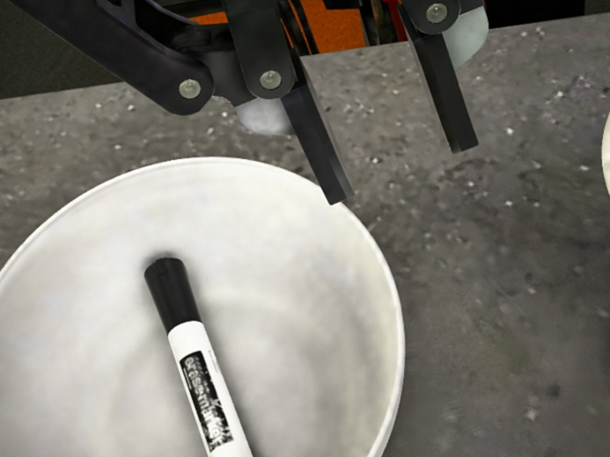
[request] Guess how far the point at x=357, y=395 is from the lens.
[reply] 43.4 centimeters
[request] Guess how far the point at x=371, y=441 is from the lens.
[reply] 41.5 centimeters
[request] Guess how far the point at x=167, y=225 is from the lens.
[reply] 46.6 centimeters
[request] Guess how far the point at x=312, y=219 is from the lens.
[reply] 43.9 centimeters
[request] Guess how far the point at x=167, y=294 is from the lens.
[reply] 45.2 centimeters
[request] Guess how far the point at x=608, y=302 is from the lens.
[reply] 44.4 centimeters
[request] Please compute the straight-line distance between the point at x=371, y=441 and the point at x=165, y=87.
[reply] 20.5 centimeters
[request] What's the range from the camera to the point at x=165, y=87?
[reply] 25.5 centimeters
